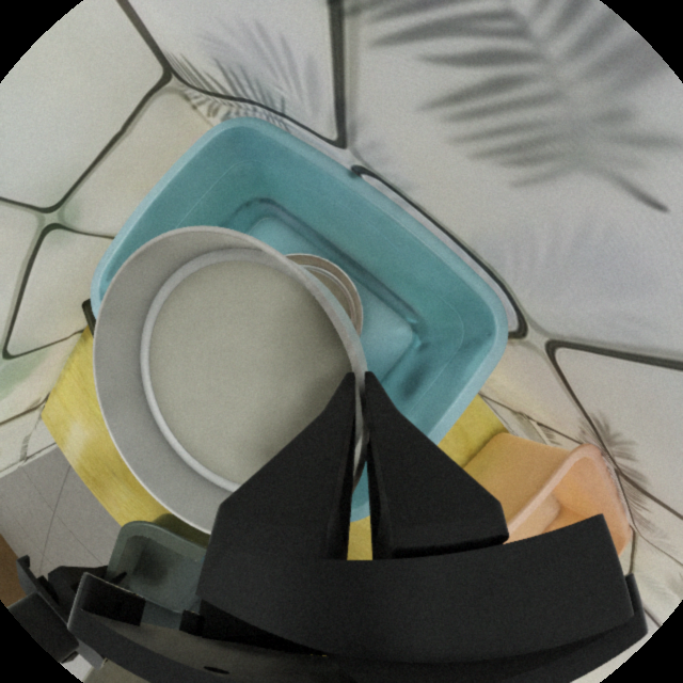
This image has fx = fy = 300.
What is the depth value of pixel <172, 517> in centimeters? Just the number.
20.2
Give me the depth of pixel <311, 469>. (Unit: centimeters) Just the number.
5.3
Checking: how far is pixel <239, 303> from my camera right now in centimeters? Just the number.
14.0
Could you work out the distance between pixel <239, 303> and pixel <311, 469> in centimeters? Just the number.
10.7
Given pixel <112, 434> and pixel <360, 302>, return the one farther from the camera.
pixel <360, 302>
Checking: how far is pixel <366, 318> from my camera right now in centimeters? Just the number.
37.3
